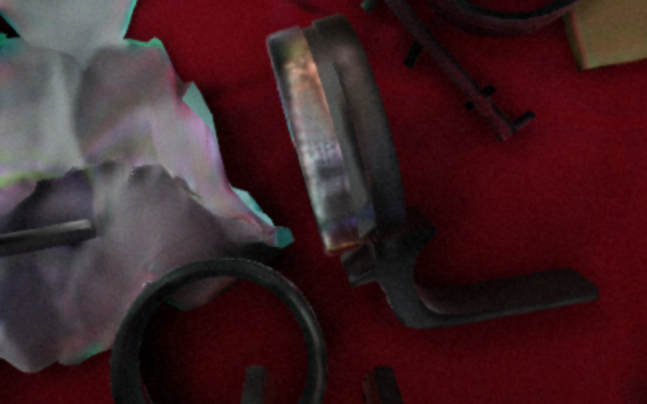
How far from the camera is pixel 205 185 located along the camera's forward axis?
0.593ft

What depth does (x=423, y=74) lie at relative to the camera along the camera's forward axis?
0.216 m

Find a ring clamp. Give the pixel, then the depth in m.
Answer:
(450, 2), 0.199 m

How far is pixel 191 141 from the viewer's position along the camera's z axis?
19.0cm

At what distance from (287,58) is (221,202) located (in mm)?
56

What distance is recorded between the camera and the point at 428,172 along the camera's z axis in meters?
0.212

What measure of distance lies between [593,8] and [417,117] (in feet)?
0.257

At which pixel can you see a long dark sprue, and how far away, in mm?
(449, 64), 204 mm

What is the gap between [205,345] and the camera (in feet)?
0.662

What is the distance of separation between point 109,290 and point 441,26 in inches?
6.37

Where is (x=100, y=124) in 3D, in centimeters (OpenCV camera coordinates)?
(-8.2, -2.9, 19.9)

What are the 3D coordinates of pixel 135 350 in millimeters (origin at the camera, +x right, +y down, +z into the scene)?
(-64, 51, 186)

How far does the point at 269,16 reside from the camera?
0.705 ft

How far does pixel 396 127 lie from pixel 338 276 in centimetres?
6.1

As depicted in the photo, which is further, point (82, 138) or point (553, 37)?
point (553, 37)

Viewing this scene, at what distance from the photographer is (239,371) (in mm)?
202

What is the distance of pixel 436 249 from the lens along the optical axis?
0.688 ft

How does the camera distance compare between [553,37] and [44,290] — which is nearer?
[44,290]
